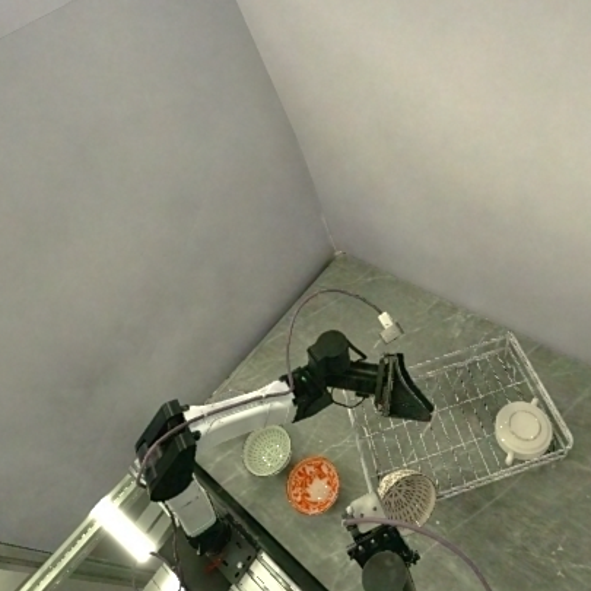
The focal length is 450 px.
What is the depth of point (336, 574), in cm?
89.6
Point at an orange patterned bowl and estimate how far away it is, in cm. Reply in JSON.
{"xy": [302, 492], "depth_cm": 98.1}
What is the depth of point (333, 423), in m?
1.088
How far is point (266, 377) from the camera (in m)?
1.203
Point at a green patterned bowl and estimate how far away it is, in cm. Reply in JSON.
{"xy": [276, 450], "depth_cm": 106.3}
